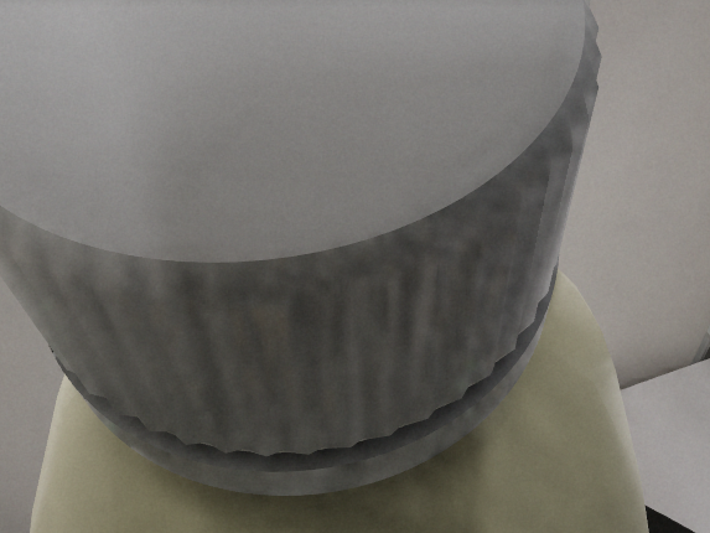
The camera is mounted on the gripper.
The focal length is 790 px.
Q: Estimate depth: the spot at (x=34, y=343).
1. 99 millimeters
2. 146 millimeters
3. 216 millimeters
A: 3
Q: Does the camera see the spot at (x=207, y=83) at a greater distance than the spot at (x=86, y=464)?
1. No
2. Yes
A: 1
Q: Find how much deeper the spot at (x=627, y=130) is than the spot at (x=51, y=71) in this image.
1. 1008 millimeters
2. 346 millimeters
3. 202 millimeters
4. 590 millimeters
A: 3
Q: how far away is the spot at (x=145, y=114) from the camera in this shot
1. 31 millimeters
2. 55 millimeters
3. 97 millimeters
A: 1
Q: From the camera, how far is the spot at (x=637, y=47)?
1. 64 millimeters
2. 212 millimeters
3. 95 millimeters
4. 142 millimeters
A: 2
Q: How far apart, point to point, are the spot at (x=627, y=130) and the spot at (x=207, y=83)?
1. 47 millimeters
2. 224 millimeters
3. 79 millimeters
4. 133 millimeters
A: 2
